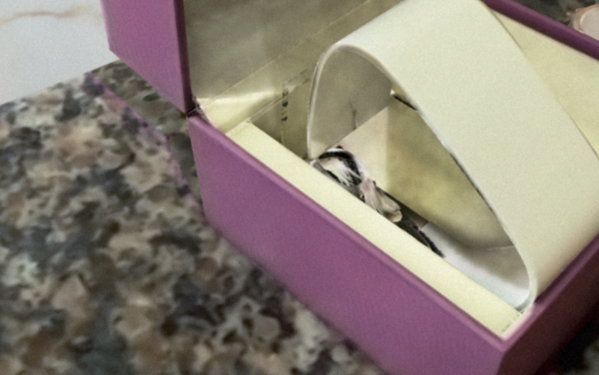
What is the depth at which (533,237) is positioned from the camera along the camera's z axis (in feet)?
0.54

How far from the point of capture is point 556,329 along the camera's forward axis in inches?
7.73

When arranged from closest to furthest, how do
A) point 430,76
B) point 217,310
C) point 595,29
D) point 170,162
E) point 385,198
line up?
point 430,76, point 385,198, point 217,310, point 170,162, point 595,29

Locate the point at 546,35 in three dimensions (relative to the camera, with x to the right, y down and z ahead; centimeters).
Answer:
(7.9, -4.8, 24.0)

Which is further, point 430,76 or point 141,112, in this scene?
point 141,112

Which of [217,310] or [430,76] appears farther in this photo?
[217,310]

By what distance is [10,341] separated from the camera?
0.22 metres

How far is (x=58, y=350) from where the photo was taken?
219 mm

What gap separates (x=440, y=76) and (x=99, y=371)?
12.7 centimetres

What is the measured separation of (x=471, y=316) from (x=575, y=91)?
0.357 feet

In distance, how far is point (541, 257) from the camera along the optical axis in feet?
0.54

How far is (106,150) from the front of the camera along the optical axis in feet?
0.90

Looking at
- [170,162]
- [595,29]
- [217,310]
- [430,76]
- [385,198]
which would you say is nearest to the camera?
[430,76]

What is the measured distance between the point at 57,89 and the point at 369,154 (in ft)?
0.43

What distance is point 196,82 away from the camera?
21.1 cm

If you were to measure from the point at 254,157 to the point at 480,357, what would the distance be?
7.7 cm

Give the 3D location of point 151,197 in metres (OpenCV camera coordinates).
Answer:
(-0.051, 0.003, 0.258)

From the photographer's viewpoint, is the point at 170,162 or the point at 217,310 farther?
the point at 170,162

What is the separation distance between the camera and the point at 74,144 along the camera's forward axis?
0.906 feet

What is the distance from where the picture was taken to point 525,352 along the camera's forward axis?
18.0 centimetres

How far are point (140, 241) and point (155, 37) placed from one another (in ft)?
0.25

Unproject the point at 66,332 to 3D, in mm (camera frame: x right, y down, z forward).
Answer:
(-69, 43, 223)

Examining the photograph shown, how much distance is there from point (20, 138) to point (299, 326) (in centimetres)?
13.3
